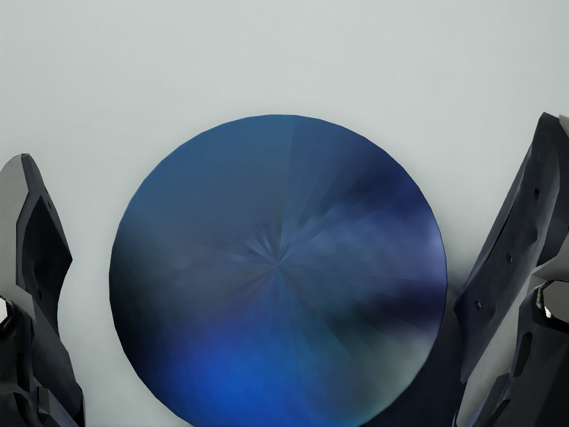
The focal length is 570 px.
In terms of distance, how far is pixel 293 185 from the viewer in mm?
132

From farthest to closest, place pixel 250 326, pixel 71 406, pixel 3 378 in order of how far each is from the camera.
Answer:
pixel 250 326 > pixel 71 406 > pixel 3 378

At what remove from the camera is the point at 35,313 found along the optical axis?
9.2 centimetres

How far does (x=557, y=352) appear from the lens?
0.231 feet

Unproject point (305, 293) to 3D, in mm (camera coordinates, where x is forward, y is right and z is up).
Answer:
(124, 5, -18)

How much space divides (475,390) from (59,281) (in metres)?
0.08

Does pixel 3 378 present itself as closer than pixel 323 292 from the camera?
Yes

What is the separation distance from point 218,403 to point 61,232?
5.0 cm

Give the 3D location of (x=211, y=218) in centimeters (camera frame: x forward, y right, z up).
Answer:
(13.0, -1.7, -0.1)

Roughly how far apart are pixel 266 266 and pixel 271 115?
0.122ft

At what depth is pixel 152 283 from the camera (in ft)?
0.41

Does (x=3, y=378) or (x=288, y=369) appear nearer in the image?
(x=3, y=378)

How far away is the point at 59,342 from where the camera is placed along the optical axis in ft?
0.34

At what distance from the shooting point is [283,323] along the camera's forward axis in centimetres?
12.2

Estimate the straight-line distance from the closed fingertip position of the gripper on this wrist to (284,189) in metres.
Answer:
0.01

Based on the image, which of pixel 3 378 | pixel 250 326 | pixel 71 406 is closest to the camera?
pixel 3 378

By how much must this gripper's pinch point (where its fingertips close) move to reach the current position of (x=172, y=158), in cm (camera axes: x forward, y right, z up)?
(0.3, -2.4, -0.2)

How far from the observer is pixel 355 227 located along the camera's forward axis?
12.9 centimetres

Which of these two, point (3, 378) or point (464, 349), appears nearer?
point (3, 378)

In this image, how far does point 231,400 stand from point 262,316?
0.02 m

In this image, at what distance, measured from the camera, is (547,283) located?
3.05 inches

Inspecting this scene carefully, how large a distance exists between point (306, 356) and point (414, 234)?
36 mm

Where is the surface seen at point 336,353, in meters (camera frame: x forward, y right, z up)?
(0.120, 0.011, -0.030)

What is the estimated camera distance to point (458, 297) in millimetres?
134

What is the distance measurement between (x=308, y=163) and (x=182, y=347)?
0.05m

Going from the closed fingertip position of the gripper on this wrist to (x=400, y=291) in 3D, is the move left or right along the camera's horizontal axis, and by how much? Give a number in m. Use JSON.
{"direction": "right", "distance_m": 0.028}
